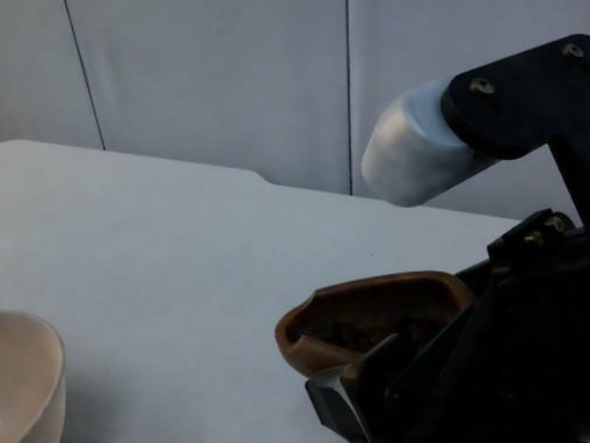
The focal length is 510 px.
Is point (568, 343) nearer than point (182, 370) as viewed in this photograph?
Yes

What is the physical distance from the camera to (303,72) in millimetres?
570

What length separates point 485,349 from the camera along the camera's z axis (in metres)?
0.15

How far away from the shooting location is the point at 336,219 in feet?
1.75

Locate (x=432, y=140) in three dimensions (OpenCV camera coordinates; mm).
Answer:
(31, -18, 113)

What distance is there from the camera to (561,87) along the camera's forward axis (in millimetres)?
132

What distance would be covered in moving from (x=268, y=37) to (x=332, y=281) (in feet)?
0.98

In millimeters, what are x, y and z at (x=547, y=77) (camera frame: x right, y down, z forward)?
(67, -38, 133)

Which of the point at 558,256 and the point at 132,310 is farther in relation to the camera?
the point at 132,310

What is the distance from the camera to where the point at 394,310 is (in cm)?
26.0

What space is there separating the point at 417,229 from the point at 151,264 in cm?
26.1

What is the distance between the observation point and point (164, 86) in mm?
666

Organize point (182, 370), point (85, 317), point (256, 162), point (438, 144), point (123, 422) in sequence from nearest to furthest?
point (438, 144)
point (123, 422)
point (182, 370)
point (85, 317)
point (256, 162)

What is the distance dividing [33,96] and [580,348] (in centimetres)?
85.3

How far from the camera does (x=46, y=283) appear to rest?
0.46 meters

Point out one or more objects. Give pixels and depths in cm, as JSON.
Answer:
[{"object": "coffee bean", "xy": [349, 336], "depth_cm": 24.3}]

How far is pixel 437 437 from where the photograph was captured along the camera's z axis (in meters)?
0.14

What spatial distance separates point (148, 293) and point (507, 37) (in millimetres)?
398
